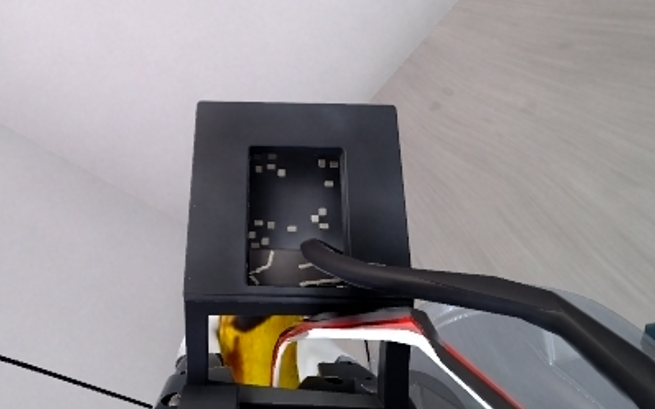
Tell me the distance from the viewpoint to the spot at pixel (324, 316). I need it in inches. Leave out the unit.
2.8

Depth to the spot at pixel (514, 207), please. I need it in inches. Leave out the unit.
20.2

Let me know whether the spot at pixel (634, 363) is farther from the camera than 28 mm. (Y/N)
Y

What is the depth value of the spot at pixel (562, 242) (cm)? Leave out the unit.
45.1

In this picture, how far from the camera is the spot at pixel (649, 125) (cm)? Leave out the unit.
44.6

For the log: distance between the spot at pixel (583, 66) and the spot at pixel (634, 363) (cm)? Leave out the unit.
61.1

